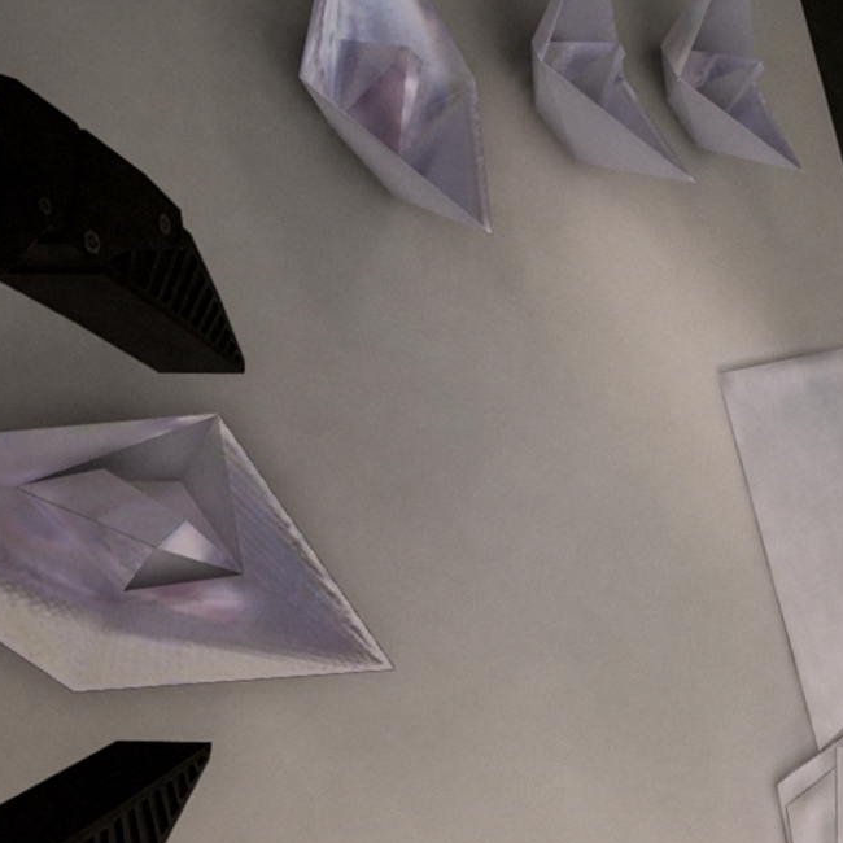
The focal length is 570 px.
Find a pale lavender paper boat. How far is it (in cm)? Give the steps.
Pixel: (126, 571)
Endpoints: (174, 416), (192, 684)
Size in the image = sqrt((192 - 174)**2 + (684 - 416)**2) = 269 px
Actual size ~ 9.2 cm
Distance from the camera = focal length * actual size / size in the image = 570 * 9.2 / 269 = 19.5 cm
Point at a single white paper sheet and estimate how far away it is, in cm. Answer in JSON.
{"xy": [802, 453], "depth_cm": 47.0}
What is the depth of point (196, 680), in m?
0.185
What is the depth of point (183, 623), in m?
0.208
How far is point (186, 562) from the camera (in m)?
0.201
